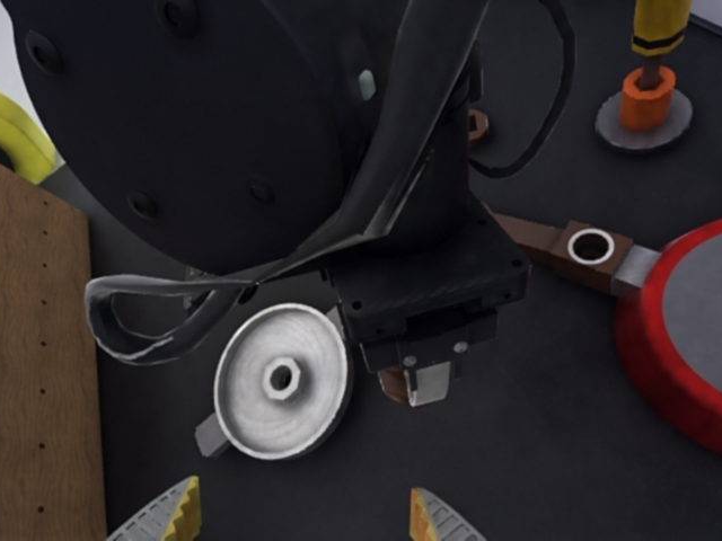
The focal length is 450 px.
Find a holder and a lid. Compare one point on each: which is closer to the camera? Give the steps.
Holder: pixel (621, 129), depth ~ 31.9 cm
Lid: pixel (301, 335), depth ~ 35.9 cm
Comparison: 31.9 < 35.9
Answer: holder
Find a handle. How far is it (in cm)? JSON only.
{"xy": [565, 242], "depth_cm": 27.9}
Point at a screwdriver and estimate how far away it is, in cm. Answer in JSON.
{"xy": [654, 32], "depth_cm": 24.8}
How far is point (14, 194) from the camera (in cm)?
50.3
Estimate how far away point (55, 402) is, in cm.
40.6
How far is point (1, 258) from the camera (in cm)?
44.0
